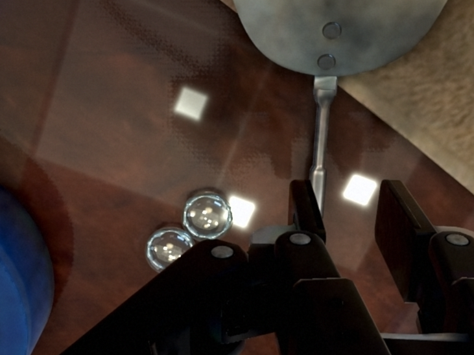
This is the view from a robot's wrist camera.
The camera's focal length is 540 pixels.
if the hand moves 0.03 metres straight ahead, does it still fall short of the glass beads at (214,221)
Return a boolean. Answer: False
What's the left-right and up-down distance between where the gripper is pointing and the glass beads at (214,221)? Answer: 0.043 metres to the left; 0.012 metres down.
Estimate how much forward motion is left before the fingertips come level with the metal spatula at (334,32). Answer: 0.014 metres.
How far to go forward till I'm level with the surface at (29,135)? Answer: 0.022 metres.
From the wrist camera, does the surface at (29,135) show up left or right of the gripper? Answer: Left.
In the camera on the hand, the metal spatula at (334,32) is how much up or down from the gripper center line? Answer: 0.052 metres up.
Could you work out how far sideways the hand has to go to line up with the metal spatula at (334,32)? Answer: 0.004 metres to the left.
